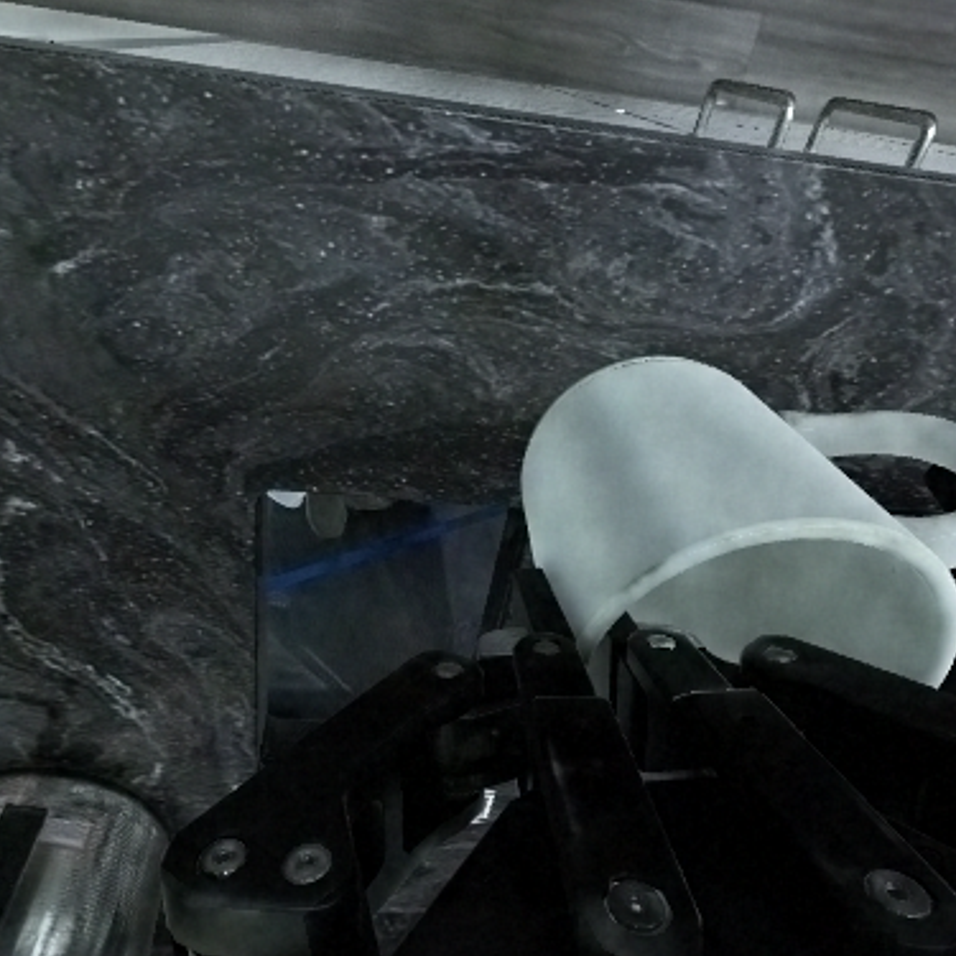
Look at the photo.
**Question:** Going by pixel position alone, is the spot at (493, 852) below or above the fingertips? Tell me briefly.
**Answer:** The spot at (493, 852) appears below the fingertips in the picture.

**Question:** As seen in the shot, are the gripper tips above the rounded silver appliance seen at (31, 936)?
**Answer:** Yes.

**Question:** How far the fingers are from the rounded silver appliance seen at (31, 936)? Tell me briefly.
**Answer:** It measures 38.7 centimetres.

